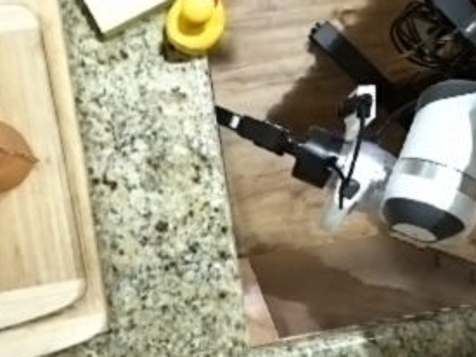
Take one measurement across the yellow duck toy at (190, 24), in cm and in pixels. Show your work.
Real span ≈ 7.3 cm
Endpoints: (167, 37), (223, 7)
Span in the image = √((223 − 167)² + (37 − 7)²) = 64 px
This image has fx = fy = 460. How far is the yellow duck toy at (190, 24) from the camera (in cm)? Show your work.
Depth = focal length × real span ÷ span in the image = 460 × 7.3 ÷ 64 = 52.5 cm
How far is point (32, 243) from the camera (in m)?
0.52
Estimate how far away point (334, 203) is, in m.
0.55
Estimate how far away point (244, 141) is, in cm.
142.1
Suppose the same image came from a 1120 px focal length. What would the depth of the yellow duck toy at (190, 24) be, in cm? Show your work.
Depth = focal length × real span ÷ span in the image = 1120 × 7.3 ÷ 64 = 127.8 cm
